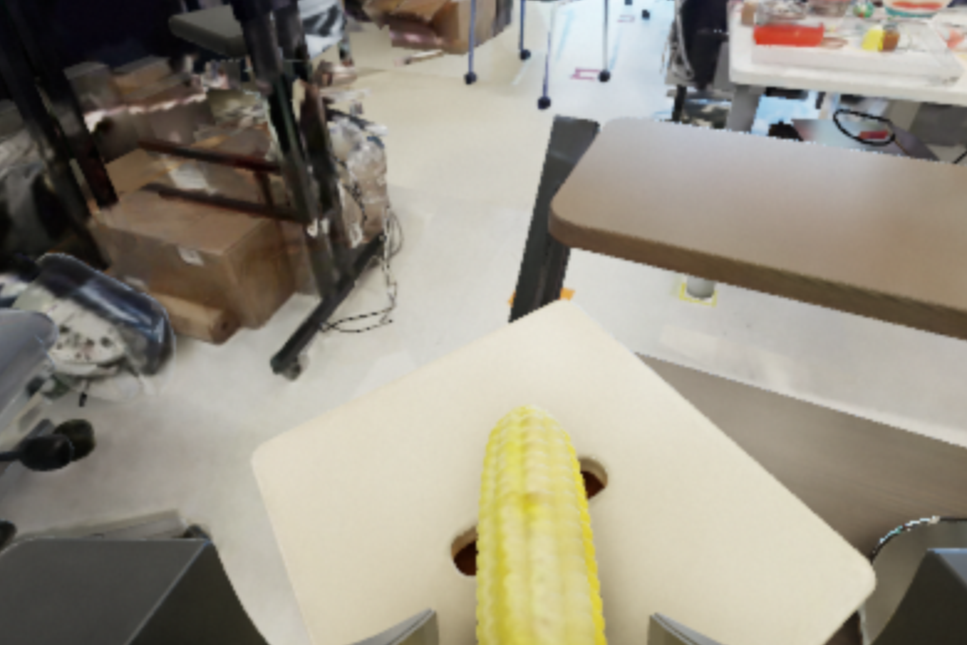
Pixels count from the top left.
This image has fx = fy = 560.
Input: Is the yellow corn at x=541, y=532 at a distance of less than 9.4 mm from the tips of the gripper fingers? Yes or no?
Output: No.
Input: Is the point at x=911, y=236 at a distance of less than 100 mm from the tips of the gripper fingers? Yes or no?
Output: No.
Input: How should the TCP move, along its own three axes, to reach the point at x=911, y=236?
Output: Right 181 mm, up 60 mm, forward 163 mm.
